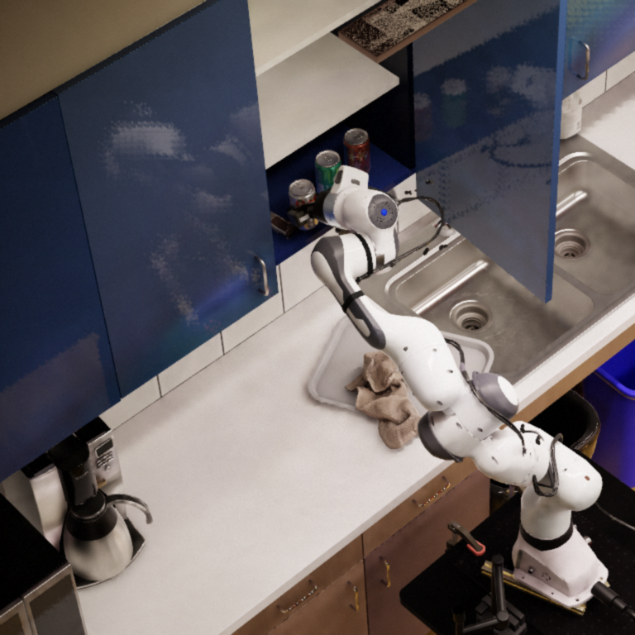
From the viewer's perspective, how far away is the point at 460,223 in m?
4.096

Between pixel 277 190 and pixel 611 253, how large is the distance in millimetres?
1254

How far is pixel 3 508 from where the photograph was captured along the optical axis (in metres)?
3.981

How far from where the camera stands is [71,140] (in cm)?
332.6

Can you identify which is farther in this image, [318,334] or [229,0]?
[318,334]

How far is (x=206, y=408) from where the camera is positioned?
4.569 metres

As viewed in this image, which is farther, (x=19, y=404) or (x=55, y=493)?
(x=55, y=493)

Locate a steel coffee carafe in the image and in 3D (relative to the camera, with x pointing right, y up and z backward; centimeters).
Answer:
(104,551), at (-47.8, -52.6, -416.2)

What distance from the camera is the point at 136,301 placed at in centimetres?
370.9

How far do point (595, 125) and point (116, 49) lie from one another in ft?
7.209

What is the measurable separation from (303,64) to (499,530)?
3.853 ft

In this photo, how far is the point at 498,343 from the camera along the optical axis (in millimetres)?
4827

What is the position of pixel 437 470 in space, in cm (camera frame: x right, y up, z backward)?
(28.7, -36.6, -442.4)

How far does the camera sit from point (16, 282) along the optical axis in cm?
343.0

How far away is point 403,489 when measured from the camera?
171.85 inches

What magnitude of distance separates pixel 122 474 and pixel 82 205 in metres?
1.161

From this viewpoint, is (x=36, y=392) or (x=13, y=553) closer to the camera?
(x=36, y=392)

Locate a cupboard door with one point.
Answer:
(197, 181)

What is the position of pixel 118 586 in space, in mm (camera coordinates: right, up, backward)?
(-453, -614, -4226)
